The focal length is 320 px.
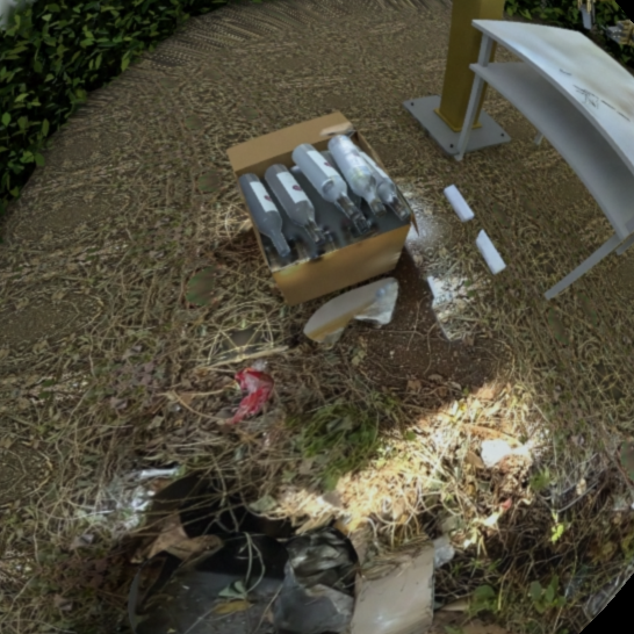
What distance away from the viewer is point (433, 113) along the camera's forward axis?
4.363 feet

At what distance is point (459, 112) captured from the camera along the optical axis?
117.7cm

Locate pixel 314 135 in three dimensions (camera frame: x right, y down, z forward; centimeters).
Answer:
(0.8, -55.1, 85.6)

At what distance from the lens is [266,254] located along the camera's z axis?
2.684 ft

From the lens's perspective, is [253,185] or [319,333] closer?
[253,185]

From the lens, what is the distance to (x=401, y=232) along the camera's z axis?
0.838 metres

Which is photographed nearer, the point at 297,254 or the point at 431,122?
the point at 297,254

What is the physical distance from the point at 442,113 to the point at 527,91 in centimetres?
61.2

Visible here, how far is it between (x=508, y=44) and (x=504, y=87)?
0.556 feet

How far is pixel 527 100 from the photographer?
2.386 feet

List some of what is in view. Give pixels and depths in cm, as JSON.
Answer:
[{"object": "curved flattened debris", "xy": [333, 317], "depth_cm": 108.0}, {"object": "clear glass bottle", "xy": [263, 221], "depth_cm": 79.2}]

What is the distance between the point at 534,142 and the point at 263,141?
5.155 ft

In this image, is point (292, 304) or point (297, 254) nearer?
point (297, 254)

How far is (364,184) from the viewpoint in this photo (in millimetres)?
735

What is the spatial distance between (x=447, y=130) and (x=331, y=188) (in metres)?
1.014

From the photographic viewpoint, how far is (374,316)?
1067mm

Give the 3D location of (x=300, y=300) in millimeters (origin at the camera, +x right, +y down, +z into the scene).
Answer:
(-58, -58, 1083)

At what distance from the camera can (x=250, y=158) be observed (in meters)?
0.850
